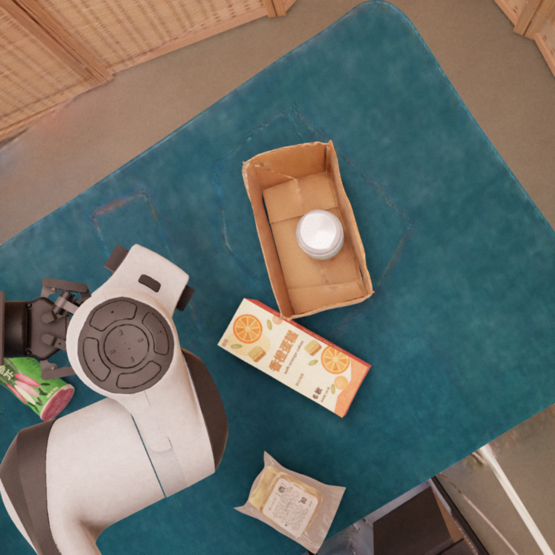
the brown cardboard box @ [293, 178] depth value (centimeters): 105
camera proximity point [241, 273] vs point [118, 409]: point [118, 409]
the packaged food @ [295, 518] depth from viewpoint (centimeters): 97
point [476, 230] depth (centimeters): 102
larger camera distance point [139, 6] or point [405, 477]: point [139, 6]
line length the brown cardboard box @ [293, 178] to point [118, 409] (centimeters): 62
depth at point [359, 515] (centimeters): 101
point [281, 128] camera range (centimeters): 108
